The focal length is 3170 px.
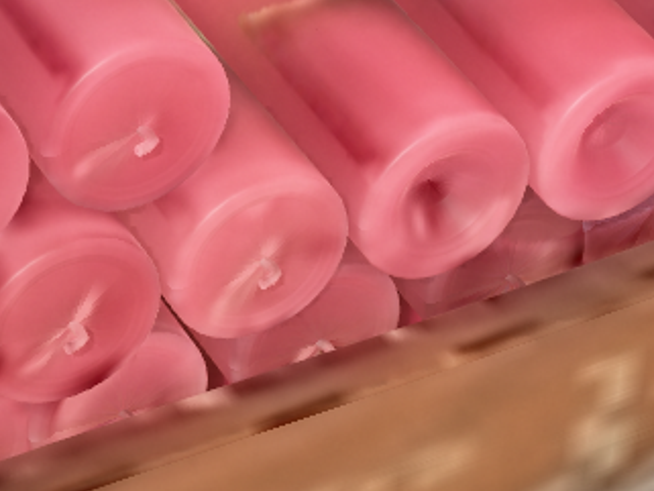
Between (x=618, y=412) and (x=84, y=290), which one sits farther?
(x=618, y=412)

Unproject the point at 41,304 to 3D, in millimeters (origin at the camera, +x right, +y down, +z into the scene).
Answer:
(-48, 10, 531)

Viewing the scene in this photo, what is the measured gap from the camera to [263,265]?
54.8cm

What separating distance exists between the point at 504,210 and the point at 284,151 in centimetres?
4.7

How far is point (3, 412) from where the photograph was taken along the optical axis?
550 mm

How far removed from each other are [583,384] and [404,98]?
0.064 meters

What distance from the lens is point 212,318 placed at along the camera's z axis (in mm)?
553

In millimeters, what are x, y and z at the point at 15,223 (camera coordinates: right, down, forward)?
(-52, -4, 530)

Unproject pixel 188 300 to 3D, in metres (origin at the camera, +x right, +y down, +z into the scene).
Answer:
(-0.024, 0.009, 0.546)

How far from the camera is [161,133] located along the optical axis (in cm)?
53.4

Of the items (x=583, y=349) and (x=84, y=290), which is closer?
(x=84, y=290)

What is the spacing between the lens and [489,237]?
574mm

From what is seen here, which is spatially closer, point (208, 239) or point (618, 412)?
point (208, 239)

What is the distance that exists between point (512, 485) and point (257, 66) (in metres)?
0.091

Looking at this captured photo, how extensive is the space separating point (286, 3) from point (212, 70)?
53 millimetres

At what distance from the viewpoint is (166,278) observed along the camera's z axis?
0.544 meters

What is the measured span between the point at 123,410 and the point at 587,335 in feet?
0.278

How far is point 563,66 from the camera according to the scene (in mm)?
568

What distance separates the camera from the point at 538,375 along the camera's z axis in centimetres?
57.0

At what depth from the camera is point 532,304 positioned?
569 millimetres

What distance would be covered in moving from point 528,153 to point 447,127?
2.5 centimetres
